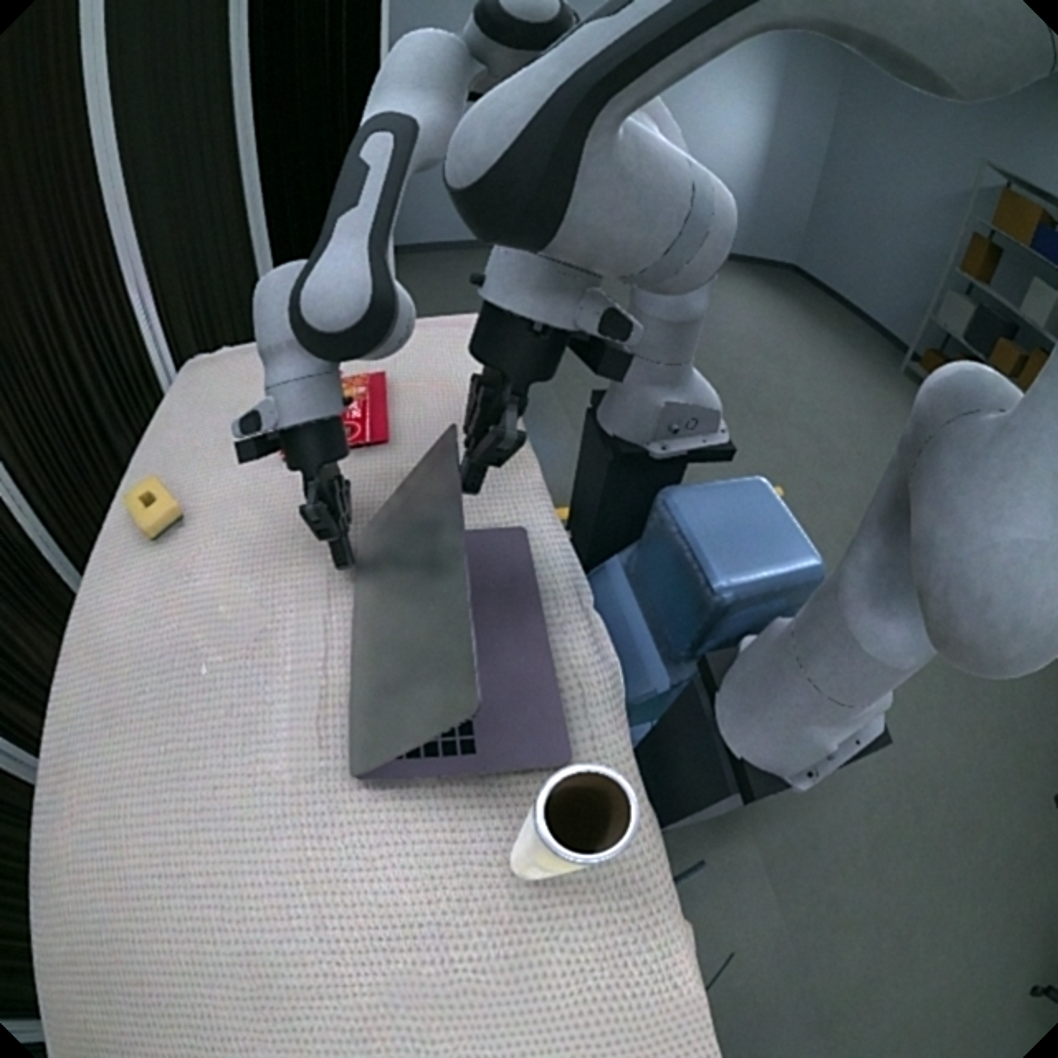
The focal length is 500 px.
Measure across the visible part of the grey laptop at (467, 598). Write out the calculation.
Physical size ≈ 21.0 cm
Opposite edges: (352, 609), (538, 592)
Apparent size = √((538 − 352)² + (609 − 592)²) = 187 px
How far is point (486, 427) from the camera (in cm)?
40.2
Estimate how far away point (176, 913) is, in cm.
28.9
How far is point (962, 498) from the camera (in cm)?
17.2
